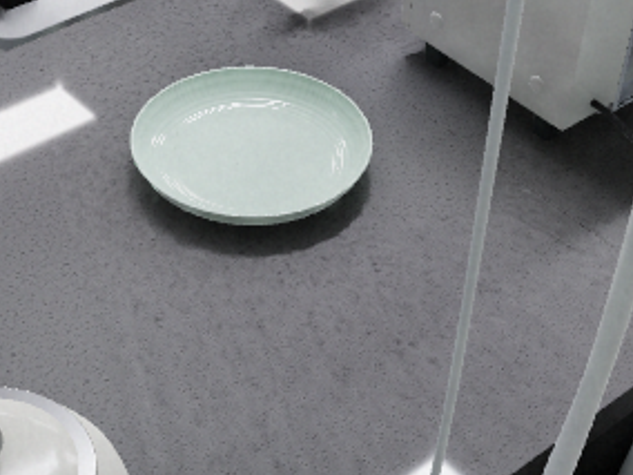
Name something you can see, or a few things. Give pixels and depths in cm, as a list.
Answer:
- light green plate [293, 172]: 105.9 cm

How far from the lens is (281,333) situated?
36.64 inches

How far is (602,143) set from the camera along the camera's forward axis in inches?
43.80

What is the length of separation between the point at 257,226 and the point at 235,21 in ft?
0.943

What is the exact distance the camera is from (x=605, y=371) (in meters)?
0.710

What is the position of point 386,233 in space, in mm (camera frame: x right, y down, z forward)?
(55, -3, 1016)

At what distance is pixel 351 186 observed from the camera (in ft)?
3.319

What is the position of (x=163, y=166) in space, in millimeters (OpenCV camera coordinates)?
(-123, -57, 1055)

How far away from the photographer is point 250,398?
884mm

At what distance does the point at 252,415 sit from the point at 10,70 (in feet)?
1.469

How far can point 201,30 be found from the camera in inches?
47.72

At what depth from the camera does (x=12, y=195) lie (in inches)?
40.52

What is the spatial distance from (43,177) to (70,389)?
22.9 cm

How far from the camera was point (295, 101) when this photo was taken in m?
1.119
